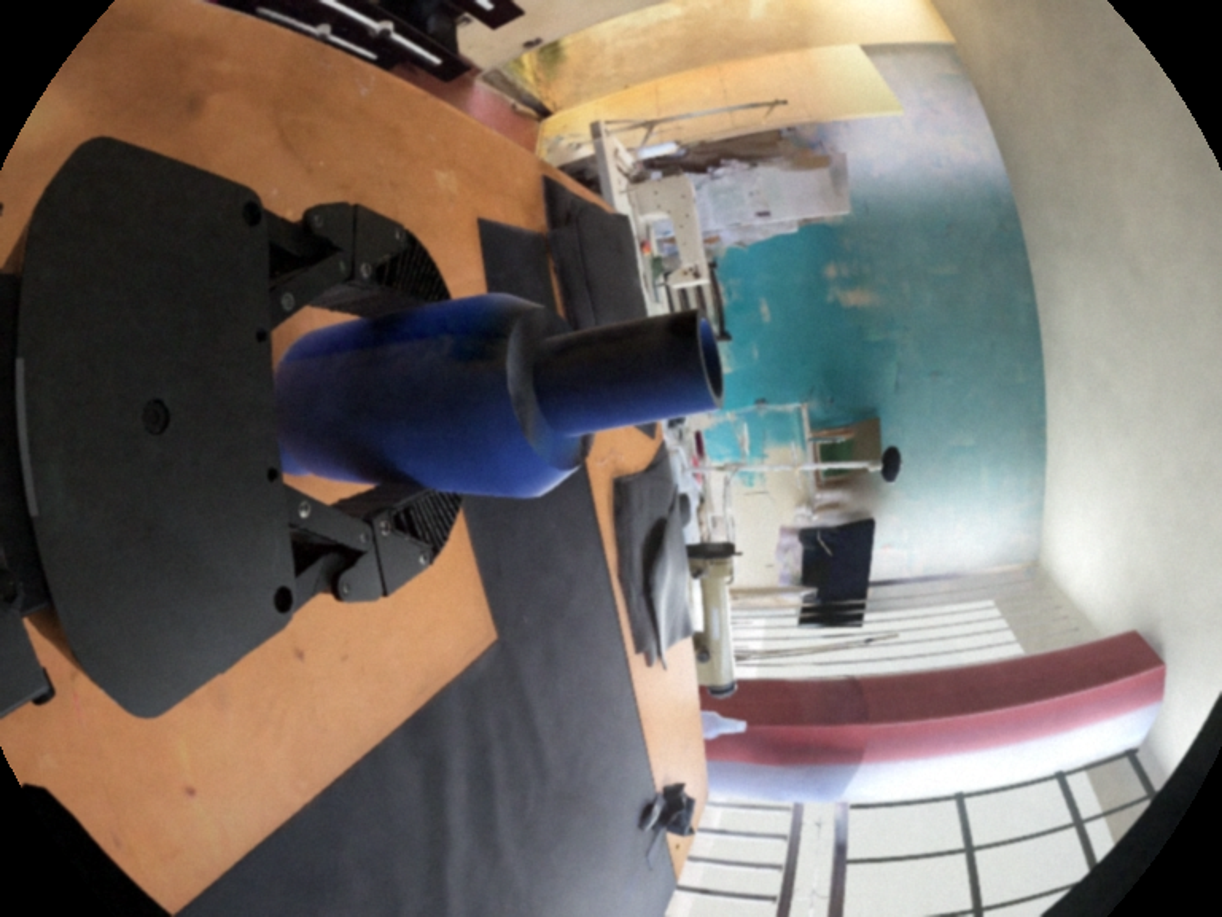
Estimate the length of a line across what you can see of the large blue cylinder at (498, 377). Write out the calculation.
True size ≈ 6.1 cm
Edge pixels: (490, 494), (505, 294)
Size in pixels = √((505 − 490)² + (494 − 294)²) = 201 px
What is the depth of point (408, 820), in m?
0.256
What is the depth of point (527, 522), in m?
0.464
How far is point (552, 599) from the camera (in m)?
0.490
